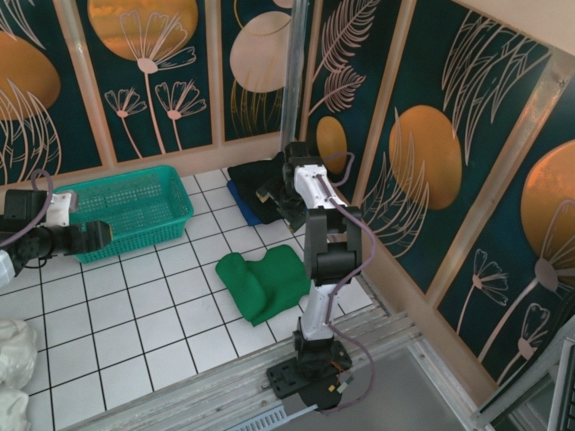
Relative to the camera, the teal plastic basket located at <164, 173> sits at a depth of 130.8 centimeters.
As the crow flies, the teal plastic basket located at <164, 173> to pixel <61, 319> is 51.3 centimeters.
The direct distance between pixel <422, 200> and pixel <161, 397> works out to 73.7 centimeters.
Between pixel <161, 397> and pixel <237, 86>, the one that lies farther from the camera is pixel <237, 86>.
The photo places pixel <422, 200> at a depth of 94.3 centimeters.
